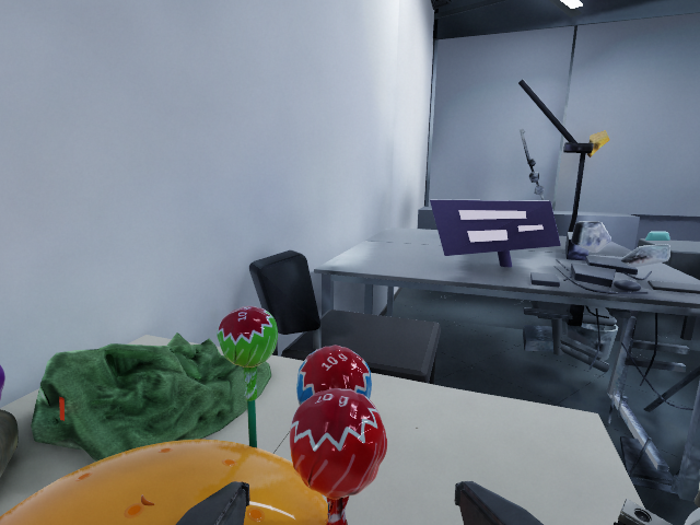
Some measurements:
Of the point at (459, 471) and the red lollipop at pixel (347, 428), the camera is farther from the point at (459, 471).
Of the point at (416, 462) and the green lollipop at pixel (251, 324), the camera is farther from the point at (416, 462).
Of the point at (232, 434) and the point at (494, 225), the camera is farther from the point at (494, 225).
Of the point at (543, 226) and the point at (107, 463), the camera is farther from the point at (543, 226).
